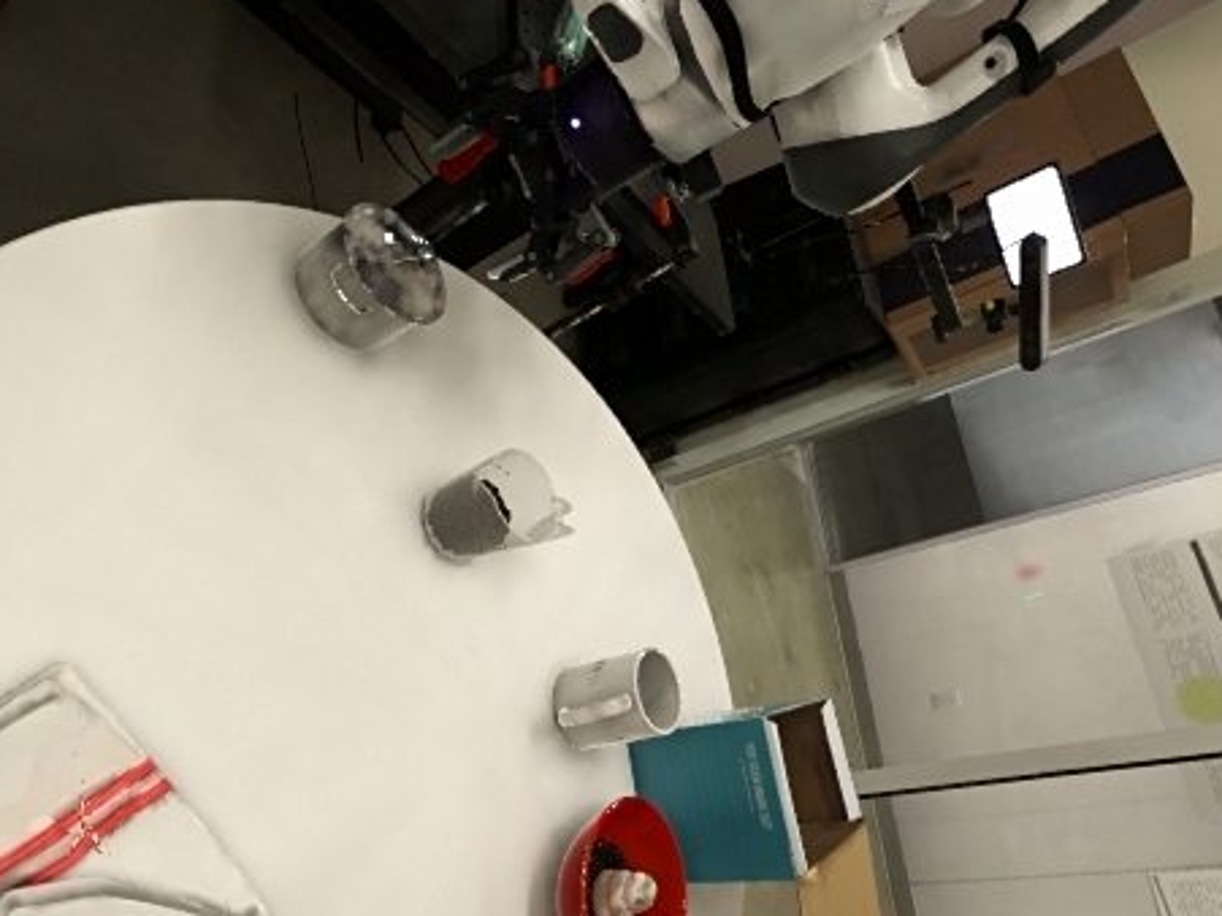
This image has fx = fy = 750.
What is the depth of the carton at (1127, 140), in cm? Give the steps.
True size ≈ 53.4 cm
Edges: (1098, 56), (1170, 264)
Apparent size = √((1170 - 1098)² + (264 - 56)²) = 220 px
Distance from the camera = focal length × true size / apparent size = 750 × 53.4 / 220 = 182.0 cm
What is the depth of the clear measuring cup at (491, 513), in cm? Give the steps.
True size ≈ 11.2 cm
Edges: (433, 543), (552, 484)
Apparent size = √((552 - 433)² + (543 - 484)²) = 133 px
Distance from the camera = focal length × true size / apparent size = 750 × 11.2 / 133 = 63.2 cm
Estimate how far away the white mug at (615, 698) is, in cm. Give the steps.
True size ≈ 12.3 cm
Edges: (552, 710), (679, 687)
Apparent size = √((679 - 552)² + (710 - 687)²) = 129 px
Distance from the camera = focal length × true size / apparent size = 750 × 12.3 / 129 = 71.5 cm
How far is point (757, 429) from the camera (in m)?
2.436
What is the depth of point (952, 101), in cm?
49.3
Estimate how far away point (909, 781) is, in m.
1.939
